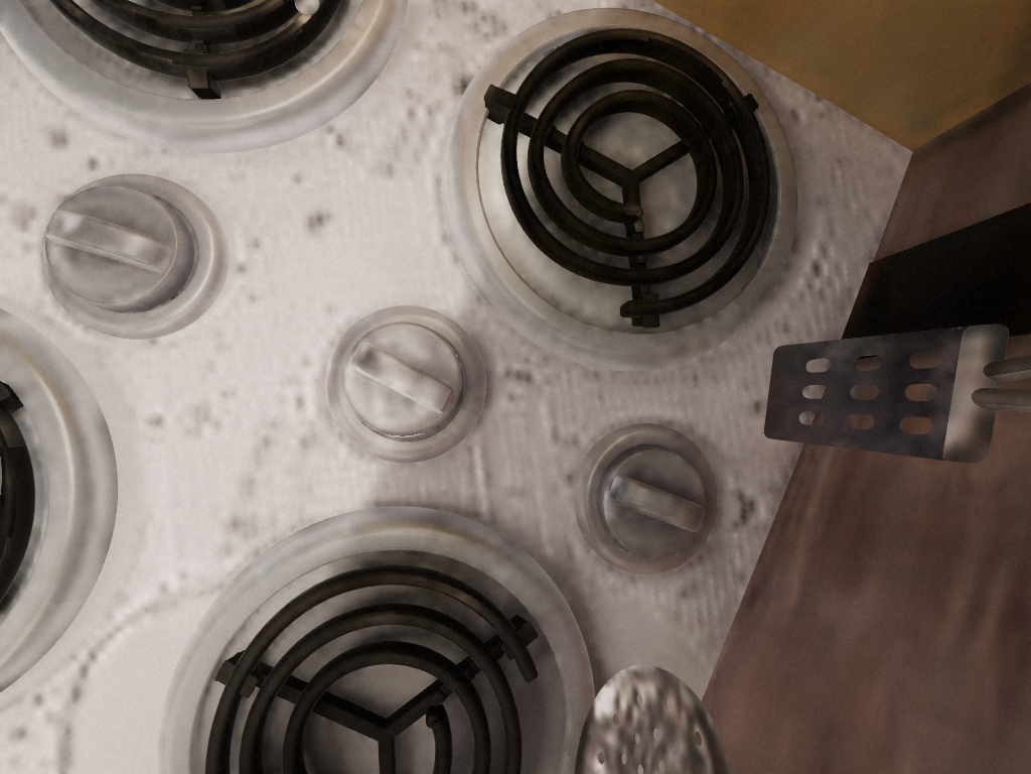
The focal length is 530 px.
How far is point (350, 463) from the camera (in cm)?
17.9
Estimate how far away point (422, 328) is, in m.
0.175
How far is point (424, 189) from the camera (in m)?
0.190
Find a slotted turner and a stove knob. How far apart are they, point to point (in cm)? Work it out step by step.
Slotted turner: at (979, 379), depth: about 10.0 cm
Stove knob: at (107, 248), depth: about 15.5 cm
Gap in the image plane: about 21.0 cm
Depth gap = 15.5 - 10.0 = 5.5 cm
Straight-line distance = sqrt(gap in the image plane^2 + depth gap^2) = sqrt(21.0^2 + 5.5^2) = 21.7 cm
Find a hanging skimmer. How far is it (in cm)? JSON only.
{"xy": [618, 686], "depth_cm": 12.8}
